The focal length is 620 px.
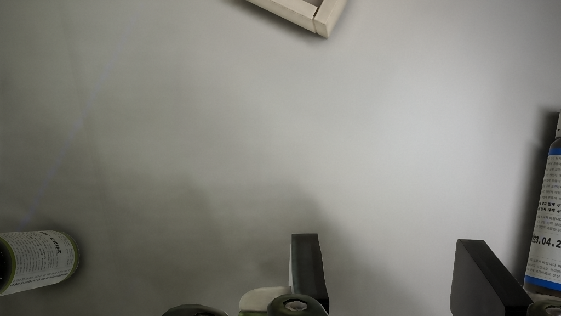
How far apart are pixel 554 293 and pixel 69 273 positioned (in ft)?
0.668

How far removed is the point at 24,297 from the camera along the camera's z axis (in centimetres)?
28.5

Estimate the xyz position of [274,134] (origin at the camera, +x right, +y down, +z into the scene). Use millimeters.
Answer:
(-3, -11, 280)

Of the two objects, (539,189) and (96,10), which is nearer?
(539,189)

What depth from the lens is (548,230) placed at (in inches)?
9.63

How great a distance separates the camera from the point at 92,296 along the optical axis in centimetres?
28.2

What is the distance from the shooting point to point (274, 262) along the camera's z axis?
0.275 metres

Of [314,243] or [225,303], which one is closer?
[314,243]

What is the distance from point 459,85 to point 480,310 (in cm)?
14.7

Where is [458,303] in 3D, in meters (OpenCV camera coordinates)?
(0.047, 0.038, 0.164)

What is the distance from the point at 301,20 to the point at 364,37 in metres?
0.032

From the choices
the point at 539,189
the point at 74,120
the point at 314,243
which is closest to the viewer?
the point at 314,243

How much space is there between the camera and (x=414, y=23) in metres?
0.278

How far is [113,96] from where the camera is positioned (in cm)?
29.0

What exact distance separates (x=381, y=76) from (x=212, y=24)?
0.267 feet

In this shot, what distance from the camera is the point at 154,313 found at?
0.913 ft

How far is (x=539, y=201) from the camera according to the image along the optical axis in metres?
0.265
